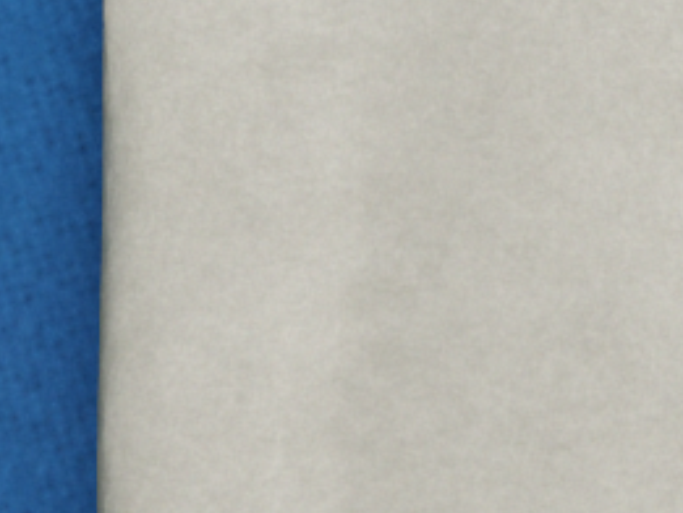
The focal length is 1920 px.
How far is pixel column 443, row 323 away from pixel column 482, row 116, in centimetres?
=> 1.5 cm
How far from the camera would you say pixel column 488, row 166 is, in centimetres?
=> 14.0 cm
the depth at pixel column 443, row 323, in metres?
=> 0.140 m
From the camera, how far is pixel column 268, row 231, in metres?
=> 0.138 m
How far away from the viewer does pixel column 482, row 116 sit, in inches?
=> 5.5 in
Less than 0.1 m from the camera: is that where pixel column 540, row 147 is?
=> no
